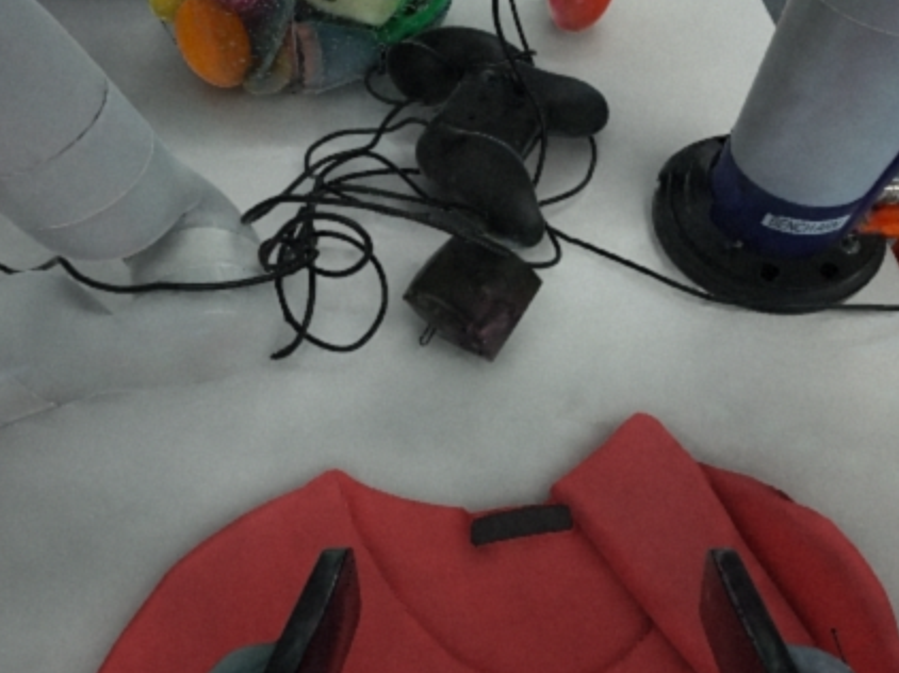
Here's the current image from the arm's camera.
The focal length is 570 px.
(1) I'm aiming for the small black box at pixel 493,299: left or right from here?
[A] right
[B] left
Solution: [B]
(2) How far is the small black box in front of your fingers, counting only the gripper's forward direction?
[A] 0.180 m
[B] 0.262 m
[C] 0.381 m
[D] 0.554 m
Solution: [A]
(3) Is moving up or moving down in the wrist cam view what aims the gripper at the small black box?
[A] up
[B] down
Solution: [A]
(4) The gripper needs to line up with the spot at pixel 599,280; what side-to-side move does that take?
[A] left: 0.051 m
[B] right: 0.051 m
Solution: [B]
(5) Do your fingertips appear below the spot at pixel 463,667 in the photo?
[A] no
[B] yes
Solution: [A]
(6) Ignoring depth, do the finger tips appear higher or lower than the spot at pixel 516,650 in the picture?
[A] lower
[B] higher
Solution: [B]
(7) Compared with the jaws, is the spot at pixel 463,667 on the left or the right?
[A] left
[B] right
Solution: [A]
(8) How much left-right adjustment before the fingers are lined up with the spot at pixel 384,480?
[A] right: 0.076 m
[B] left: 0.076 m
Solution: [B]
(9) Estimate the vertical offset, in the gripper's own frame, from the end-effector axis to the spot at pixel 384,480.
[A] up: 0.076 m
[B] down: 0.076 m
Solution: [B]
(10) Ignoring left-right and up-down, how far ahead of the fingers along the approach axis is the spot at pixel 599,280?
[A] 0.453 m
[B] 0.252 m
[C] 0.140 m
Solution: [B]
